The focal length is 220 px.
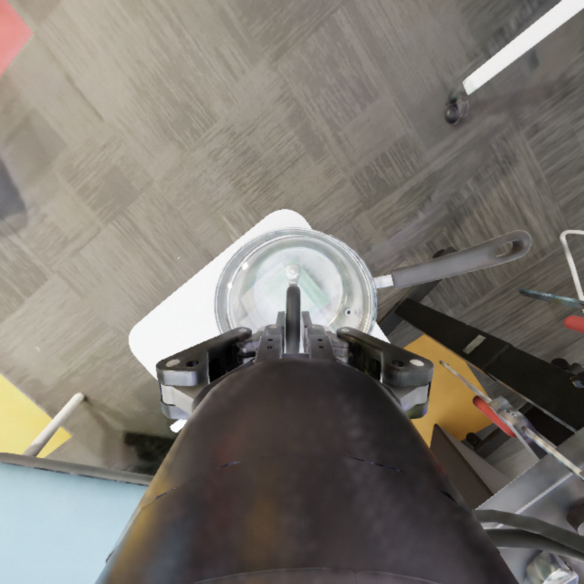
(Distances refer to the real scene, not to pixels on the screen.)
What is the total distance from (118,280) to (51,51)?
33.11 inches

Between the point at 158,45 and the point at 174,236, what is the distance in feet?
2.180

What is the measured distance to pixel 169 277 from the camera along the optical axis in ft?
3.205

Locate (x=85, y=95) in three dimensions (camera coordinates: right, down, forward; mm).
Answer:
(-770, -732, 835)

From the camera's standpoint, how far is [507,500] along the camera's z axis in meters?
0.277

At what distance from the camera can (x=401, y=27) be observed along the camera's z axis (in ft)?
2.569

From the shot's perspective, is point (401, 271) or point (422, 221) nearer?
point (401, 271)

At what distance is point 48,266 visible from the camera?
0.972 m

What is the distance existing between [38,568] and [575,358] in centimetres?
221.4

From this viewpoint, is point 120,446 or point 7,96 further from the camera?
point 120,446

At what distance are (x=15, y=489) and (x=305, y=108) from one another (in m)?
1.591

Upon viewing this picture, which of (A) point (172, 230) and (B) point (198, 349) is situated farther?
(A) point (172, 230)

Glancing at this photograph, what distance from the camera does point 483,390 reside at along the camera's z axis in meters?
1.076

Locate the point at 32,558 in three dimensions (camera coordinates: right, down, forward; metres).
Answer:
(-0.814, 0.837, 0.703)

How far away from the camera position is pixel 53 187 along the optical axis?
35.59 inches

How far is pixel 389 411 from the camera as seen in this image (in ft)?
0.174

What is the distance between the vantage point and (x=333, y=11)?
0.775 metres
